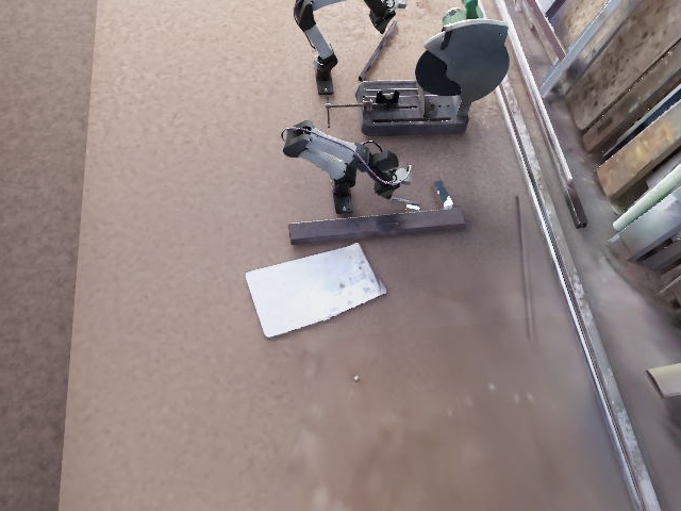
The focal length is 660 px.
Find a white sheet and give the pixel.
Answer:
(310, 297)

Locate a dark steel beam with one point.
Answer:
[381, 227]

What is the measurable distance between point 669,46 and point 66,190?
233.9cm

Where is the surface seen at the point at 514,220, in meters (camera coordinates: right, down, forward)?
(0.688, -0.137, 2.605)

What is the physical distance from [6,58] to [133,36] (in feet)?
1.79

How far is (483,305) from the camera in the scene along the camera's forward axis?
2.41m

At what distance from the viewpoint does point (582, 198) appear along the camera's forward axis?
2680mm

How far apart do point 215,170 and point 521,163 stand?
1258 millimetres

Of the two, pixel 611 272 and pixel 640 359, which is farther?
pixel 611 272

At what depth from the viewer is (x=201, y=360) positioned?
224.1 centimetres

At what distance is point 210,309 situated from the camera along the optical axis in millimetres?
2337

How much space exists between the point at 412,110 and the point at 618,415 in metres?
1.42

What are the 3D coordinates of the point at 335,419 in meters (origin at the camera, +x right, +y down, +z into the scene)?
(-0.016, 0.542, 2.168)

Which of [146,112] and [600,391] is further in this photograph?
[146,112]

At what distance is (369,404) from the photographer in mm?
2202

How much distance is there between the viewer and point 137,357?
223.3 cm

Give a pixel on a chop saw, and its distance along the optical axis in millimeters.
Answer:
(453,63), 2430 millimeters

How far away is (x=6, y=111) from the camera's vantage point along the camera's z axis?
272.4 cm

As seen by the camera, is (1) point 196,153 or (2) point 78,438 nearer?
(2) point 78,438

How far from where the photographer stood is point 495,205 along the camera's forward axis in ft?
8.65
